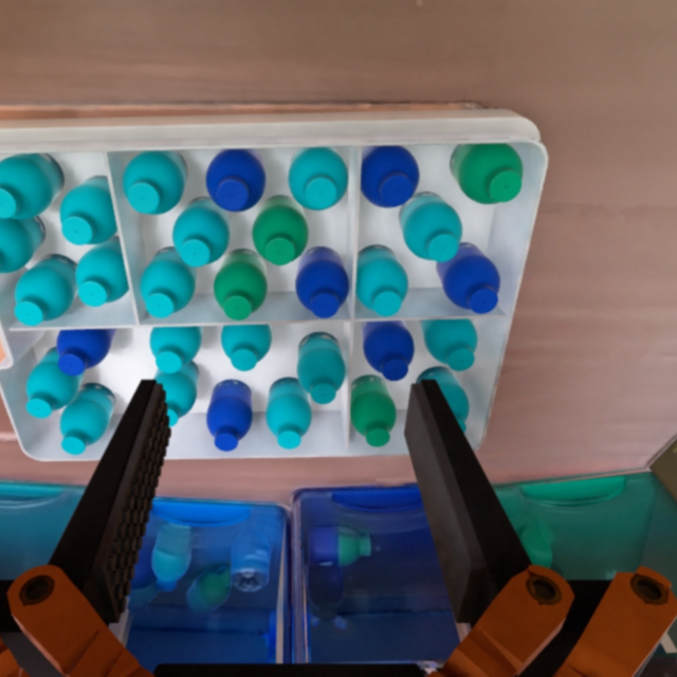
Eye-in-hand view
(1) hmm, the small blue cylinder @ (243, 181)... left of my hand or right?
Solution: left
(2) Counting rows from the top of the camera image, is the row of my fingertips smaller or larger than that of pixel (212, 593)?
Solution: smaller
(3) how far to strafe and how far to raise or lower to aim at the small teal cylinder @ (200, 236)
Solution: 0.037 meters to the left, then 0.022 meters up
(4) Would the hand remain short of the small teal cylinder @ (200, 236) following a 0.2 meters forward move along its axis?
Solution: no
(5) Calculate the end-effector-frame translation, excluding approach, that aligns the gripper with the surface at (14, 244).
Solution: 0.120 meters to the left, then 0.016 meters up
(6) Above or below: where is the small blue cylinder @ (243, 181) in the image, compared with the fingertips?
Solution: above
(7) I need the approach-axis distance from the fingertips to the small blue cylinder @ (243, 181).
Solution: 0.075 meters
